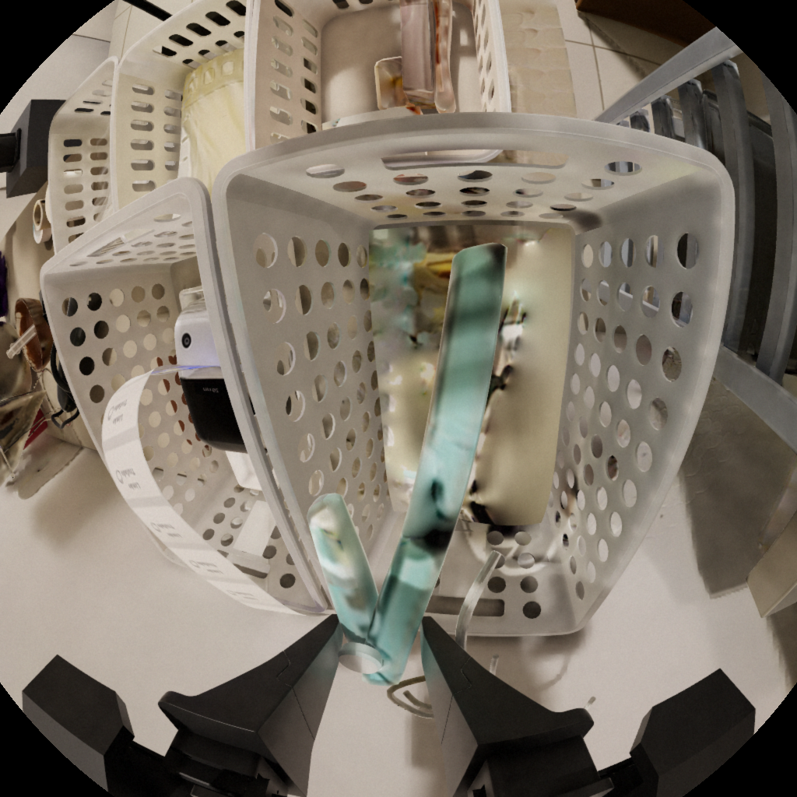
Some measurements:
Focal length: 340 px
* **in-plane offset from the tool axis to the narrow packets at (430, 84):** right by 2 cm / up by 25 cm
* **the narrow packets at (430, 84) forward distance from tips along the approach axis:** 5 cm
